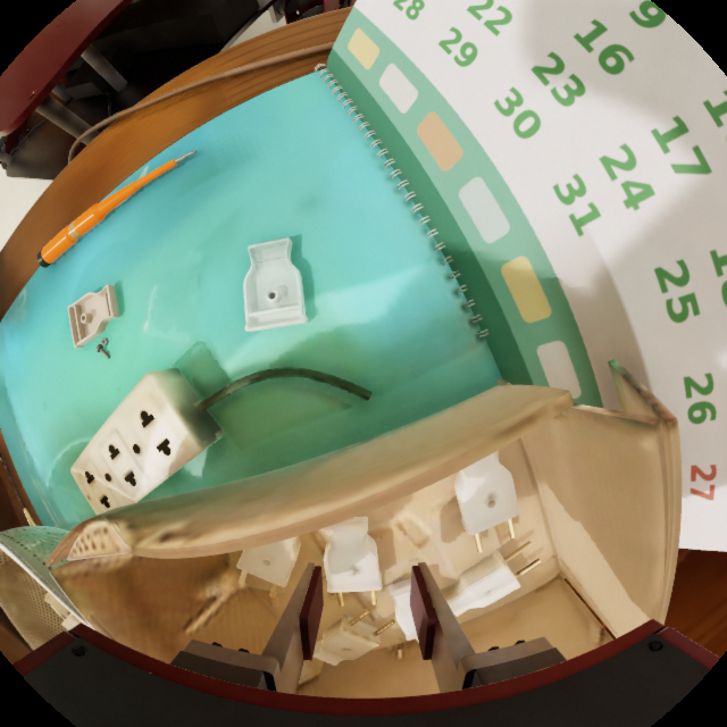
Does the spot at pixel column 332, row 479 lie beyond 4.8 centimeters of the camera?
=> Yes
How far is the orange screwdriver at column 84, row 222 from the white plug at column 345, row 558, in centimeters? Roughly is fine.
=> Estimated: 25 centimeters.
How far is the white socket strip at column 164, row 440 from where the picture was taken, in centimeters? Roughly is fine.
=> I'd estimate 12 centimeters.
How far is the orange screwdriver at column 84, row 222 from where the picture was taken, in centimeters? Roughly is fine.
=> About 13 centimeters.
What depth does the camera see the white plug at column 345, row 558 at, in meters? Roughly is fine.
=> Maybe 0.14 meters.
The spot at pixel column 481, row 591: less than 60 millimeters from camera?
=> No
